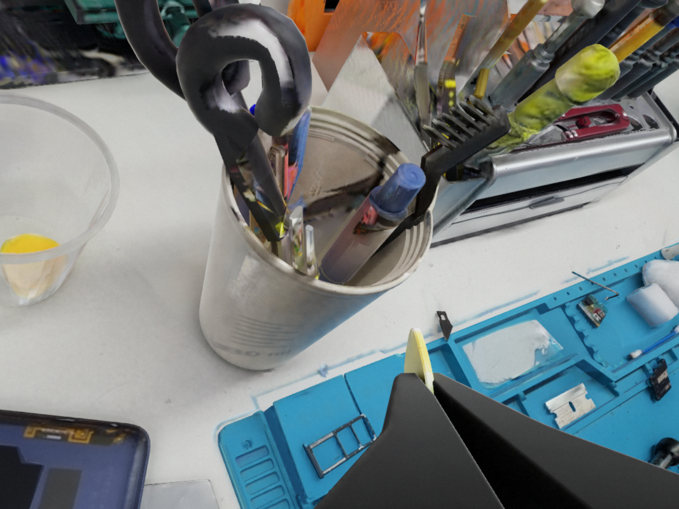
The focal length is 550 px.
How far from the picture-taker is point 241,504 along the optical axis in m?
0.250

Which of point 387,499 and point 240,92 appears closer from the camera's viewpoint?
point 387,499

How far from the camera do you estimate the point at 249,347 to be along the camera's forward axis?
0.251m

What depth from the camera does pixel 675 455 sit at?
352 mm

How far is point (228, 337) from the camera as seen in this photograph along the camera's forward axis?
253 millimetres

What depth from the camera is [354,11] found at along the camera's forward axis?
1.207 ft

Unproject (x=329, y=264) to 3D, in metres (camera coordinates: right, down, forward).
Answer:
(-0.004, 0.004, 0.232)

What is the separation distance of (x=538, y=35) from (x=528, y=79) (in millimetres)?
123

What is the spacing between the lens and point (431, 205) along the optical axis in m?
0.222

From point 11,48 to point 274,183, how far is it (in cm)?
21.3

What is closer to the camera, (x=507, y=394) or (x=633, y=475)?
(x=633, y=475)

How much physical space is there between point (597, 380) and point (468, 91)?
0.702 feet

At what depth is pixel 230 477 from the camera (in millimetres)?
255

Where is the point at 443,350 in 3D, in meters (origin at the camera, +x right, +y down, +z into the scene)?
(0.063, 0.059, 0.335)

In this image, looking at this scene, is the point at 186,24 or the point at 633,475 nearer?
the point at 633,475

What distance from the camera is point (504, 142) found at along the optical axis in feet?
0.935

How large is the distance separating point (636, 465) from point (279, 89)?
124 millimetres
